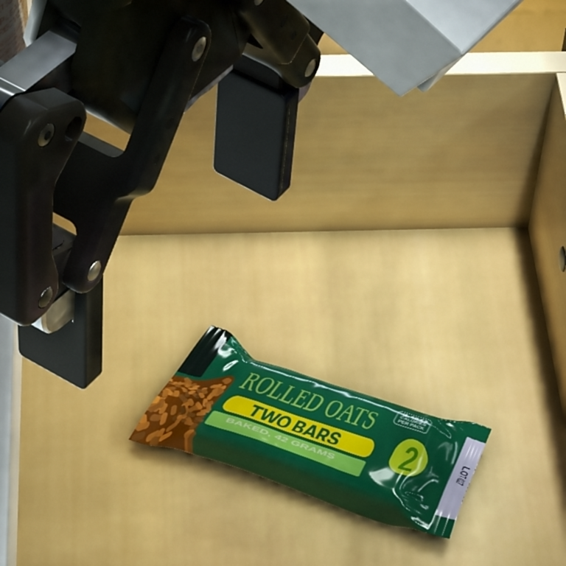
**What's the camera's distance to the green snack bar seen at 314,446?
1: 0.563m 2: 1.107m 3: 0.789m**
3: 0.789m

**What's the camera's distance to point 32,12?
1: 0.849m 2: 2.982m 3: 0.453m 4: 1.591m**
3: 0.453m

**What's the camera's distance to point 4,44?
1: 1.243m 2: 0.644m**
2: 0.644m

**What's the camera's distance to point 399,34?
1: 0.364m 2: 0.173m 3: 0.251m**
1: 0.364m

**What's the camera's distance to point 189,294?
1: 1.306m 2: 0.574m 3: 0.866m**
3: 0.866m

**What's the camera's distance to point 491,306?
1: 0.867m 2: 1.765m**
1: 0.867m

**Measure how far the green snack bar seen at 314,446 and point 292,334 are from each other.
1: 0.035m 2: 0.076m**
2: 0.076m

